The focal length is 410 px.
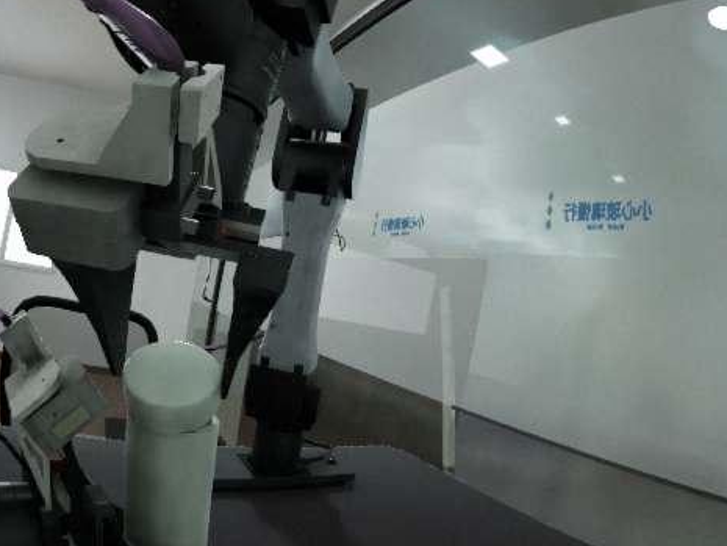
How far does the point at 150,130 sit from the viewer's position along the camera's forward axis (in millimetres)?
86

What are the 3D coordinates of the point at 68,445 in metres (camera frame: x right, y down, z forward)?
(-0.187, 0.105, 0.197)

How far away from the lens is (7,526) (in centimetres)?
12.2

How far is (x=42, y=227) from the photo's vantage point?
91mm

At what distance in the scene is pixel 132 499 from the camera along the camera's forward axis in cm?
19.7

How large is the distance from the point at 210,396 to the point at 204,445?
34 millimetres

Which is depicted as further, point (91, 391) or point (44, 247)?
point (91, 391)

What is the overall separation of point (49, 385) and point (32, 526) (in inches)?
3.32

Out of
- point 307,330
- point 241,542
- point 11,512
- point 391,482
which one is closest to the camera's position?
point 11,512

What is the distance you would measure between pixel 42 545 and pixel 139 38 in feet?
0.75

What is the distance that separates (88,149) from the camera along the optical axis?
0.10 metres

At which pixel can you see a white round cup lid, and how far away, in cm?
(186, 387), 20.9 cm

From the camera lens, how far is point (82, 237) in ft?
0.31

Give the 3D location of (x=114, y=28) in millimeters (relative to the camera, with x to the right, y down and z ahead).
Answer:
(-95, -99, 122)

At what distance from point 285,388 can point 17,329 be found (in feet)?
1.00

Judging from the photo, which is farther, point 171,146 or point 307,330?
point 307,330

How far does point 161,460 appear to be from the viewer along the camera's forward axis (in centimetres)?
19.8

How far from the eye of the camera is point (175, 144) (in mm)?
94
